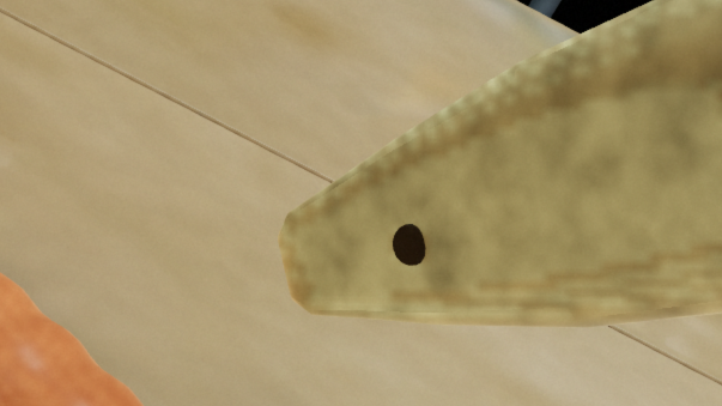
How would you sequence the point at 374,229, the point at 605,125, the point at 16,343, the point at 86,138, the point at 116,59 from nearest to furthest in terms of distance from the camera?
the point at 605,125
the point at 374,229
the point at 16,343
the point at 86,138
the point at 116,59

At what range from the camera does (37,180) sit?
1.317ft

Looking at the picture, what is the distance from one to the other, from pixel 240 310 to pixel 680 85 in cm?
21.2

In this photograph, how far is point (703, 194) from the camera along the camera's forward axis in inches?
7.90

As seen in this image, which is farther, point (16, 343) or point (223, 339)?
point (223, 339)

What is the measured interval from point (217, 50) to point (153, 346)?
127 mm

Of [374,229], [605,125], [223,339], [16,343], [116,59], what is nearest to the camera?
[605,125]

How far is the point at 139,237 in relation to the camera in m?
0.401

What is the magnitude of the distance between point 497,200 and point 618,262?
0.022m

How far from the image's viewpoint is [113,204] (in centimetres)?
40.6

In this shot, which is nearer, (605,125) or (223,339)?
(605,125)

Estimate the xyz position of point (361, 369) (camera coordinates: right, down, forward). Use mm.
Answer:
(0, 42, 398)

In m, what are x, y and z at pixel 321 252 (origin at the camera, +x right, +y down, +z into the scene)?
(-0.006, 0.008, 0.252)

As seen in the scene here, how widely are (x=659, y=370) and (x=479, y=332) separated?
2.26 inches

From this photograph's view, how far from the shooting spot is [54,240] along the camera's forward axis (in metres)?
0.388

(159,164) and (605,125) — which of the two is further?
(159,164)

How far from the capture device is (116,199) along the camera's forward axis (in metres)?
0.408

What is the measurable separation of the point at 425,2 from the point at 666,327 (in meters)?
0.149

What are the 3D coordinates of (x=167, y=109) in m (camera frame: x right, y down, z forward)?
(-0.054, -0.026, 0.444)

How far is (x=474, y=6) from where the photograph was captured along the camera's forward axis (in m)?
0.556

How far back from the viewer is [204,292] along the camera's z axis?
0.396 metres

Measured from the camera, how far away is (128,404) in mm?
314

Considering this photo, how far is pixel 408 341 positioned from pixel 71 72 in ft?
0.396
